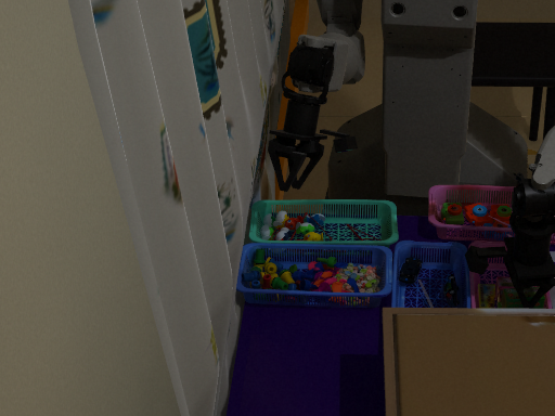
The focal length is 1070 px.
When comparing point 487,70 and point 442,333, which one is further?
point 487,70

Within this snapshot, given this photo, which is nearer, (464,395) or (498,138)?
(464,395)

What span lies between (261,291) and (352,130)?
930 millimetres

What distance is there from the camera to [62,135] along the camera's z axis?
1.107 metres

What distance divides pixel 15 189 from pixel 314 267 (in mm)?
1049

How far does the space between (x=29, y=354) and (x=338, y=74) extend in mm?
1026

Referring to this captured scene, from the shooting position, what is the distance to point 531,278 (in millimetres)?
1742

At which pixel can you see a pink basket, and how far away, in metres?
[437,193], 2.098 metres

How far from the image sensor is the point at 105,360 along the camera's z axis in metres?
1.305

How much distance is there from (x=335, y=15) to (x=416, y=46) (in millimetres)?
183

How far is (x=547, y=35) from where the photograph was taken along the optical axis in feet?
9.916

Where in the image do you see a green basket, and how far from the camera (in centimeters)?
[387, 206], 206.0 centimeters

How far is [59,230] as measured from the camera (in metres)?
1.103

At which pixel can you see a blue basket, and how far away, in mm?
(460, 269), 1961 mm

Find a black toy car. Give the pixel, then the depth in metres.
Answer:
(414,269), 1.945 metres

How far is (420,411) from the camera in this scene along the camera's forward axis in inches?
59.60

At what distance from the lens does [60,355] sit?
3.661 feet

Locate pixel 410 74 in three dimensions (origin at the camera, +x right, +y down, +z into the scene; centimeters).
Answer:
(27.7, -27.9, 222.5)

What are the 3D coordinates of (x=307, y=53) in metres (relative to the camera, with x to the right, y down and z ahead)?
(0.051, -0.263, 1.816)

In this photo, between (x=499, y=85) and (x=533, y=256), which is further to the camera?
(x=499, y=85)

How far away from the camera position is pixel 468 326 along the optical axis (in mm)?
1646
